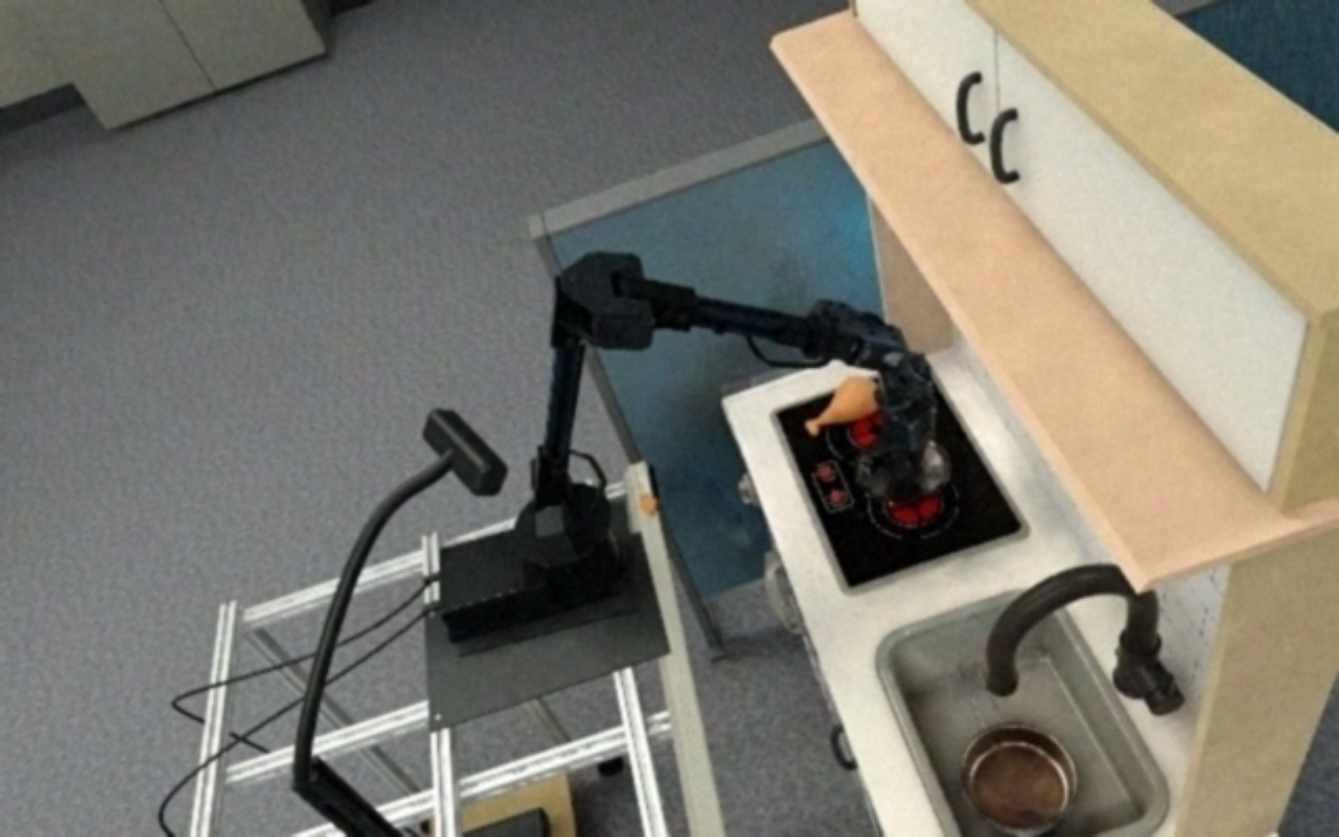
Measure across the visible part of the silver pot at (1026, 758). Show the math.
Actual size ≈ 8.6 cm
Edges: (964, 793), (1027, 724)
Size in the image = √((1027 − 964)² + (793 − 724)²) = 93 px
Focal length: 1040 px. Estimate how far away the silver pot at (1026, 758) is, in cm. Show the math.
Distance from the camera = focal length × actual size ÷ size in the image = 1040 × 8.6 ÷ 93 = 96.2 cm
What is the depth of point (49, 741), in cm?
201.9
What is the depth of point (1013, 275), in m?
0.655
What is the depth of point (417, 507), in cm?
220.2
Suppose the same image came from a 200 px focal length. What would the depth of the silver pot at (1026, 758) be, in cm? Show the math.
Distance from the camera = focal length × actual size ÷ size in the image = 200 × 8.6 ÷ 93 = 18.5 cm
